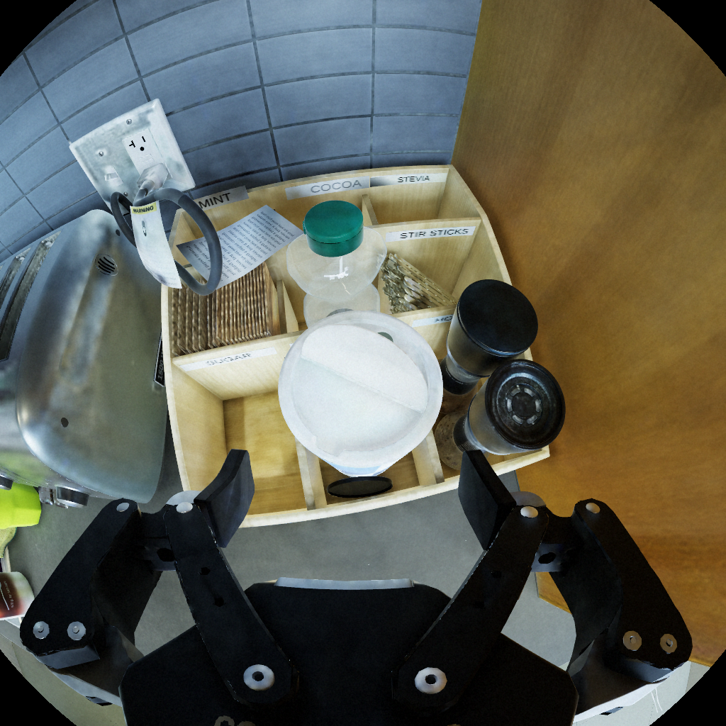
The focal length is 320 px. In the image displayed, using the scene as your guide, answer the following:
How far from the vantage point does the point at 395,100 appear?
0.231m

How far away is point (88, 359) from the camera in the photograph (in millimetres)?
180

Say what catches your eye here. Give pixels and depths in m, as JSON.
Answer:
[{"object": "black container", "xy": [503, 412], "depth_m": 0.179}, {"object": "warning tag", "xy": [144, 208], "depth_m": 0.163}]

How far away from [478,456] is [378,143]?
31.4 cm

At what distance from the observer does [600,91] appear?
0.094 metres

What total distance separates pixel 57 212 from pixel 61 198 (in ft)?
0.077

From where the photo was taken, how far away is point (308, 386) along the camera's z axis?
0.485 ft

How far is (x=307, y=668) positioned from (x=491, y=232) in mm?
303

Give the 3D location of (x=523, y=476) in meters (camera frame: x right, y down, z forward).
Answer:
(0.165, 0.117, 0.285)

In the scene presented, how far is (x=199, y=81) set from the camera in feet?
0.563

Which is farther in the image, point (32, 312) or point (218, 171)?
point (218, 171)

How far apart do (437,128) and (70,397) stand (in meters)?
0.408

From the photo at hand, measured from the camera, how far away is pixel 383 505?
0.710ft

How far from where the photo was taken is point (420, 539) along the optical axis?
279 millimetres

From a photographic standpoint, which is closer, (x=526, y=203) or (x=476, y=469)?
(x=476, y=469)

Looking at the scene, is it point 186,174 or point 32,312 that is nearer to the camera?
point 32,312

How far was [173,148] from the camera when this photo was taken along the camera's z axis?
0.717ft

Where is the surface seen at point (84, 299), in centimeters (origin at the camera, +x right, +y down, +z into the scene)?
(-22.2, -5.0, 18.1)
